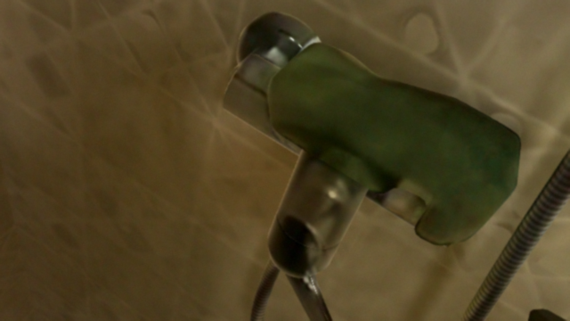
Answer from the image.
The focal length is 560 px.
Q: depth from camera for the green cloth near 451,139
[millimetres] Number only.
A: 300
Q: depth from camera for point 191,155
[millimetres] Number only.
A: 510
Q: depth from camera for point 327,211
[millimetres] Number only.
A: 315
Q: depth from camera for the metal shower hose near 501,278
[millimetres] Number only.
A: 334
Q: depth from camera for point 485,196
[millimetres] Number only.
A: 291
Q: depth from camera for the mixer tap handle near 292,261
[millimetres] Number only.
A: 343
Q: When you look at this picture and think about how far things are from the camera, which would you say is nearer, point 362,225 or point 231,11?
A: point 231,11
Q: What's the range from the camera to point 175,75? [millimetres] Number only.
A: 454
